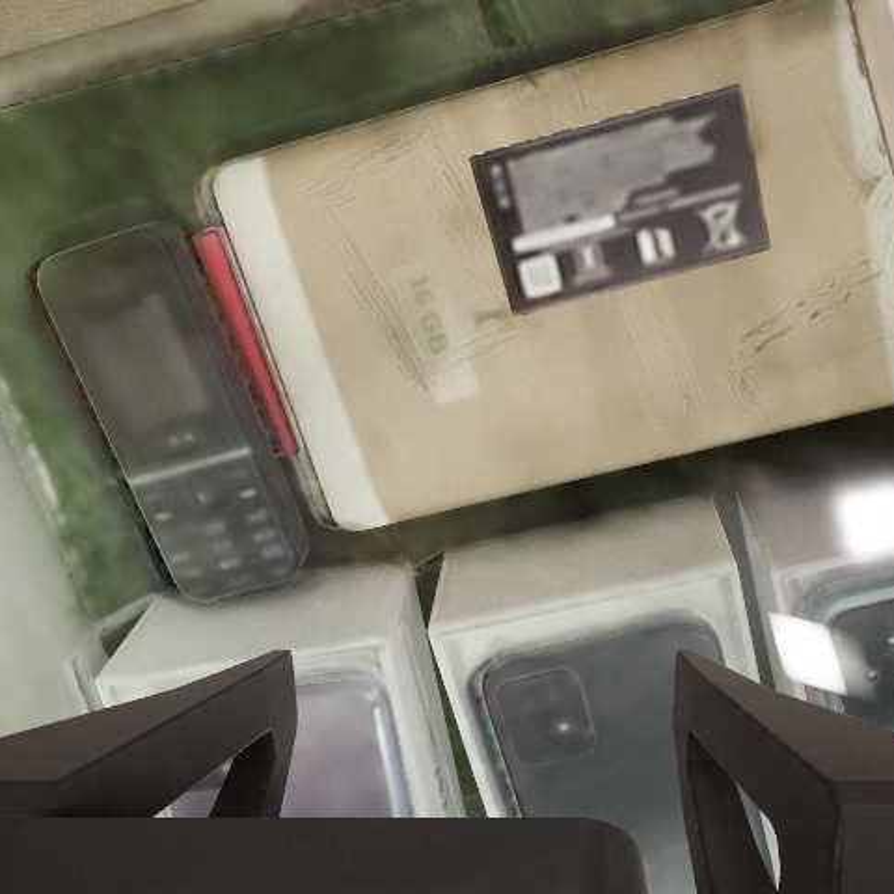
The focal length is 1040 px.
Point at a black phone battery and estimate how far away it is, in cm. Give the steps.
Pixel: (634, 213)
Edges: (490, 237), (755, 165)
Apparent size = √((755 - 490)² + (237 - 165)²) = 275 px
Physical size ≈ 5.3 cm
Distance from the camera = focal length · physical size / apparent size = 1040 · 5.3 / 275 = 20.0 cm
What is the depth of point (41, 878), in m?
0.08
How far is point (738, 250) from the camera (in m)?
0.21
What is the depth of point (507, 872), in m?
0.08
